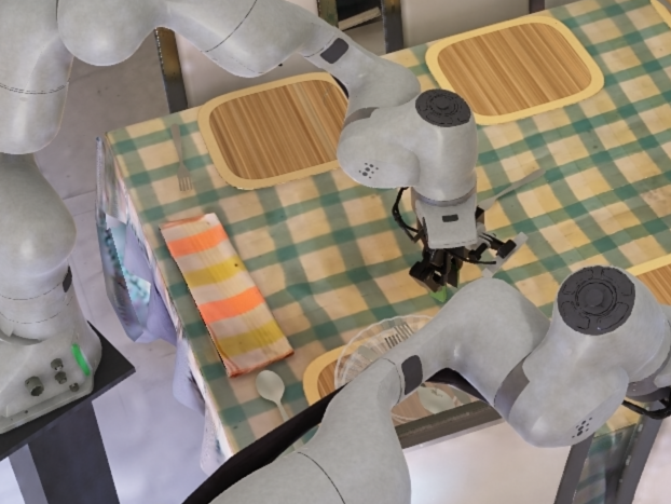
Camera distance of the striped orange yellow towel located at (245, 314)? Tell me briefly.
2.22 m or so.

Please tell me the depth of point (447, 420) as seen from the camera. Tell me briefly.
Somewhere near 1.73 m.

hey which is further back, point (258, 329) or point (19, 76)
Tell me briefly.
Point (258, 329) is further.

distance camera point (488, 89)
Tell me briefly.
2.57 m, roughly.

